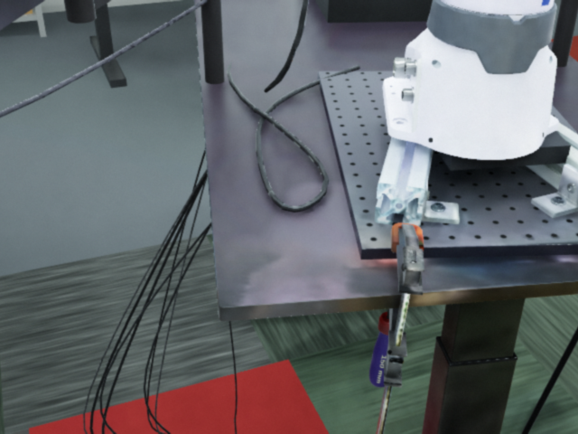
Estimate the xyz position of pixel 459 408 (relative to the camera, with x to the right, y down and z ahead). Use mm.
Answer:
(197, 221, 851)

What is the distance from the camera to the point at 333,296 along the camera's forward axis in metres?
0.65

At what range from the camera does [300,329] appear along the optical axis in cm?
190.1

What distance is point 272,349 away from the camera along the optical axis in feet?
6.03

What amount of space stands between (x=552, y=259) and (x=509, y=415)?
1058mm

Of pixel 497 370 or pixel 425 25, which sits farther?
pixel 425 25

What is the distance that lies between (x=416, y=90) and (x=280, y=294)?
0.25 m

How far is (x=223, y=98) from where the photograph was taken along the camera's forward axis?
1015 mm

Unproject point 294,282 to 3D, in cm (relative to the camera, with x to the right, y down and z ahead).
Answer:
(0.5, 5.9, 66.3)

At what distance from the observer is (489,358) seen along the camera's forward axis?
2.698 feet

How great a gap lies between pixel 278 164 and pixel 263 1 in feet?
2.18

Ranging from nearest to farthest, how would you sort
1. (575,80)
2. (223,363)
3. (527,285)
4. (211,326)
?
1. (527,285)
2. (575,80)
3. (223,363)
4. (211,326)

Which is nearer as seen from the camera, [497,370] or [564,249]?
[564,249]

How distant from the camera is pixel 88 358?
181.4 centimetres

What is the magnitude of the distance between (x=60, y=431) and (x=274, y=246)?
1.11 metres

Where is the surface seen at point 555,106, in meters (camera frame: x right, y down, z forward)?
(0.369, -0.153, 1.013)

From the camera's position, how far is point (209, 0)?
0.99 meters

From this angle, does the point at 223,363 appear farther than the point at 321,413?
Yes

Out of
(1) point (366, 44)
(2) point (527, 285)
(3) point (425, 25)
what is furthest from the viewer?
(3) point (425, 25)

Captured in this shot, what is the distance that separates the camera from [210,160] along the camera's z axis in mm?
859

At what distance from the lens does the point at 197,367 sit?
5.854 ft

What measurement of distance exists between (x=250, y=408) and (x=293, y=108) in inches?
35.29

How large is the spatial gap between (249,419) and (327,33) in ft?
2.84
